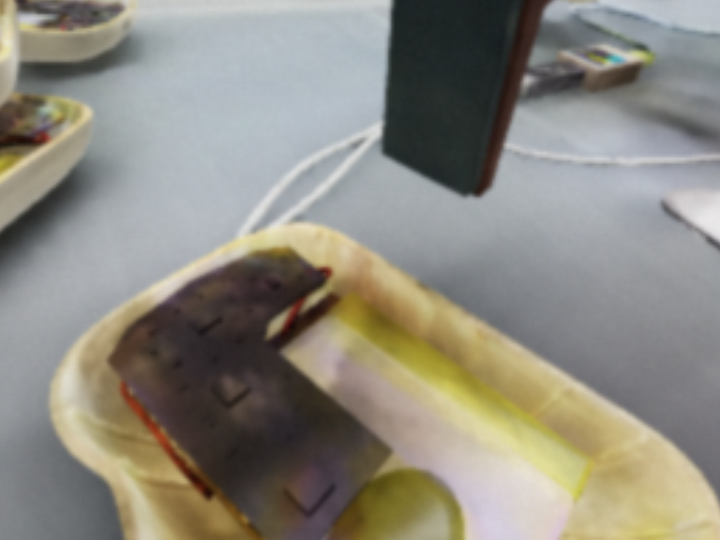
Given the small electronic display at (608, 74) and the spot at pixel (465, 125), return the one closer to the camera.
spot at pixel (465, 125)
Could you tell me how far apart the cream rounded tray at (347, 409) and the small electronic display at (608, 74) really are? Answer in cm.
21.2
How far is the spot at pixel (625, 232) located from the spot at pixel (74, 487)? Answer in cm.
14.4
